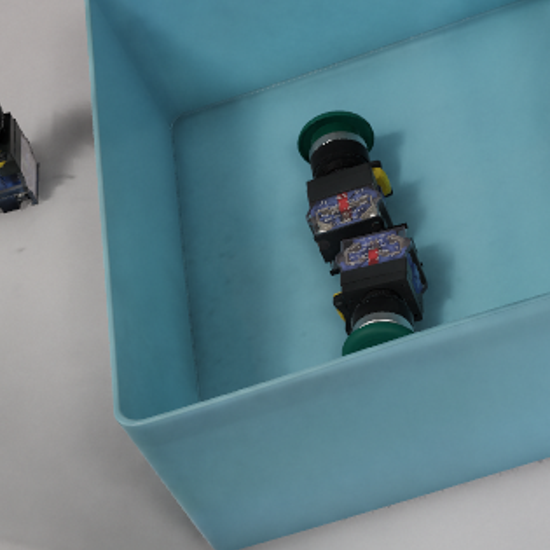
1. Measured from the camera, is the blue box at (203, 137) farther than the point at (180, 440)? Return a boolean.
true
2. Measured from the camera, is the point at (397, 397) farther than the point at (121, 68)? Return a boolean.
false
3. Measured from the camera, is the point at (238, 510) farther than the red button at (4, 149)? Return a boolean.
false
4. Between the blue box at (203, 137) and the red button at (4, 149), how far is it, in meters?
0.10
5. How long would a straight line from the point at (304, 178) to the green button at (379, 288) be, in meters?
0.13
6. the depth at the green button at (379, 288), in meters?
1.39
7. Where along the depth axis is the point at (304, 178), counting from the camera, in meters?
1.50
